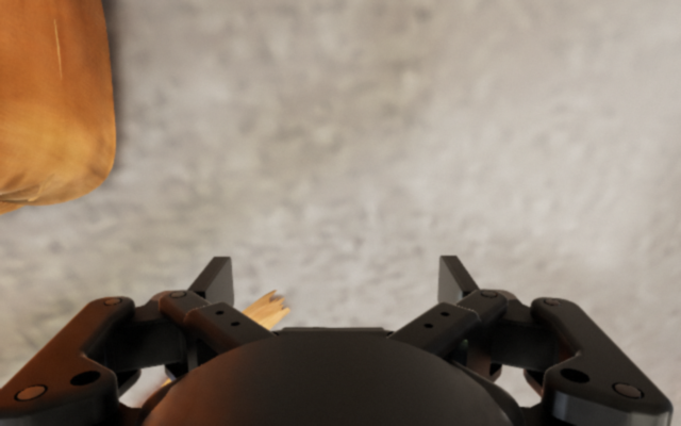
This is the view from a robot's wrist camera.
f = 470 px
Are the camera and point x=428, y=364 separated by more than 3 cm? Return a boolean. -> true
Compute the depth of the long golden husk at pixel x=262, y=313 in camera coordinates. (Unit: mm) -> I'd estimate 351 mm.
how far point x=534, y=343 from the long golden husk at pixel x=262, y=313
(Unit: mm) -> Close to 241 mm.
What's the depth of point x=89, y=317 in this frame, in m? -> Maybe 0.134 m.
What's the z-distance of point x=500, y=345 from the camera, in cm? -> It's about 14.7 cm away.
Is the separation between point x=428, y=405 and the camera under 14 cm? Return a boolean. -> true
